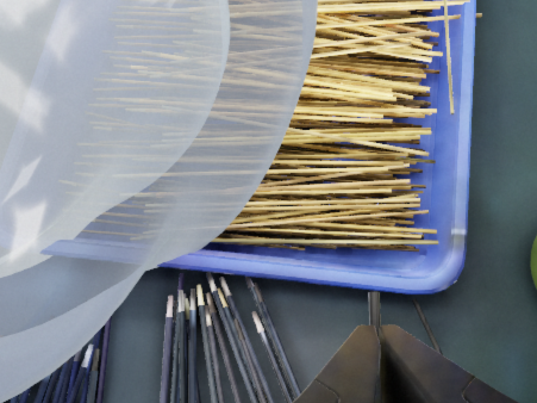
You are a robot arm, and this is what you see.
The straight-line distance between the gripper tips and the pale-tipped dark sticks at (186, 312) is 13.7 cm.
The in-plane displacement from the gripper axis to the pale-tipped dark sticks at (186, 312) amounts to 8.1 cm to the left and 3.9 cm down.
